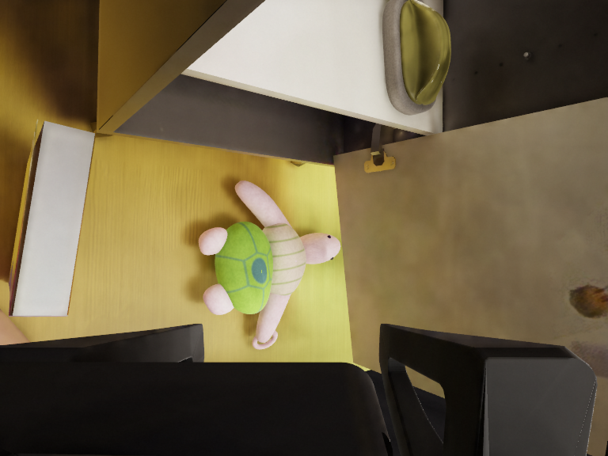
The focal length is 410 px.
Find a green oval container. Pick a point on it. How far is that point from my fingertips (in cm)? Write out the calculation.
Where the fingertips would meet: pixel (291, 340), depth ≈ 14.8 cm
Green oval container: pixel (408, 94), depth ≈ 47.3 cm
Ahead = object depth - fingertip depth = 47.3 - 14.8 = 32.5 cm
Right of the fingertips ≈ 12.7 cm
Down from the fingertips ≈ -19.7 cm
Distance = √(ahead² + right² + down²) = √(32.5² + 12.7² + (-19.7)²) = 40.1 cm
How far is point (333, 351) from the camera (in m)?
0.873
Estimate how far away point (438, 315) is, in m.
0.561
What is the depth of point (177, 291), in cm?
67.0
